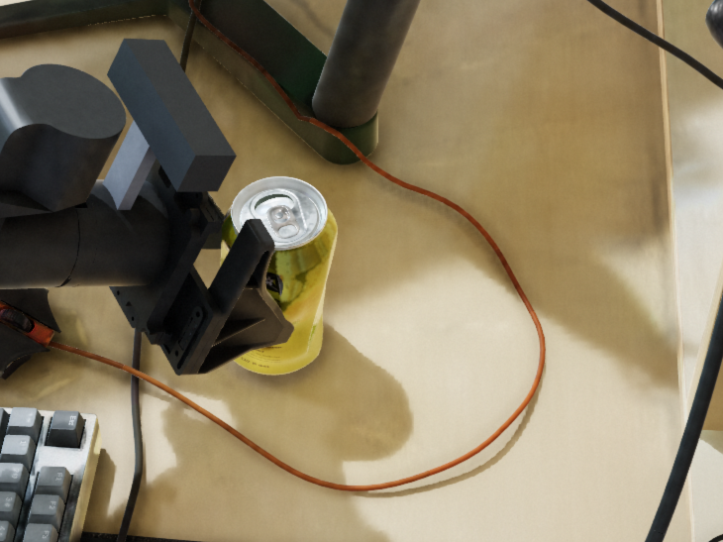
Taking depth into account, the black cable at <673, 50> and point <151, 62> are 0.3m apart.
The 3D distance between the dark cable at <134, 385> and the orange cable at <192, 7> comes to 0.3m.
In this image, the depth of the orange cable at <192, 7> is roughly 1.6m.
Looking through the camera, point <151, 62> is about 1.3m away.
The range from the camera to the black cable at <673, 50> is 1.4m.
